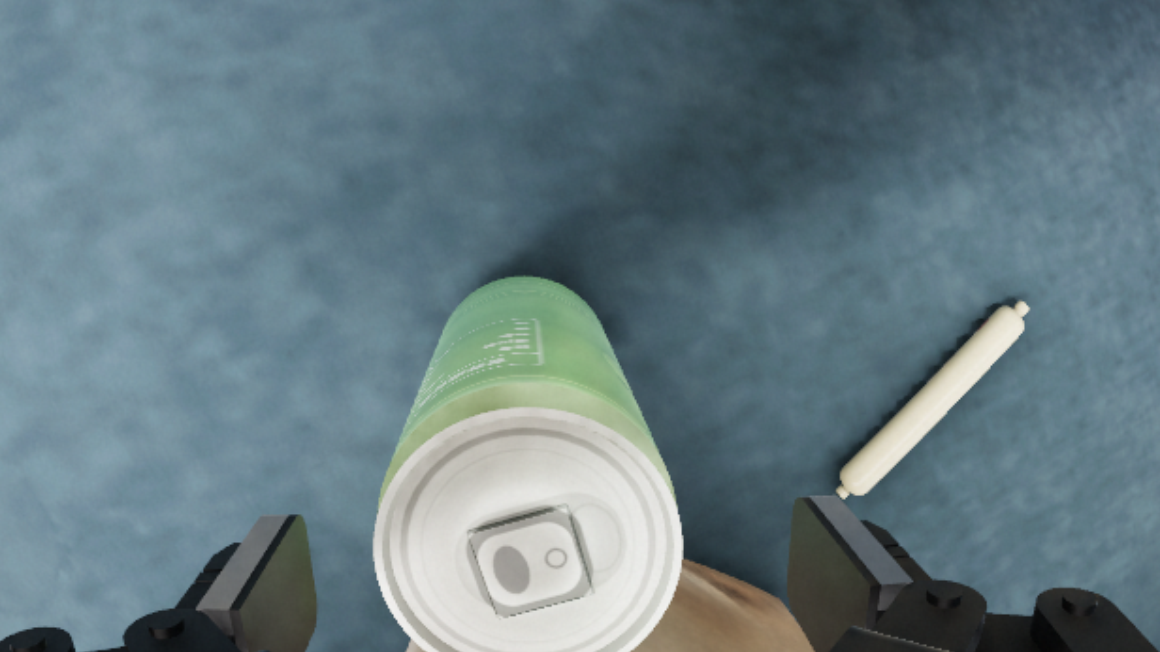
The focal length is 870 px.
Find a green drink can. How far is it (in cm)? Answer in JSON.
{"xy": [556, 436], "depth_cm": 14.3}
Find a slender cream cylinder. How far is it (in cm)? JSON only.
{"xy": [916, 411], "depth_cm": 28.7}
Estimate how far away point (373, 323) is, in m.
0.277
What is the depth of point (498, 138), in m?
0.262
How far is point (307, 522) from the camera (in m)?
0.295
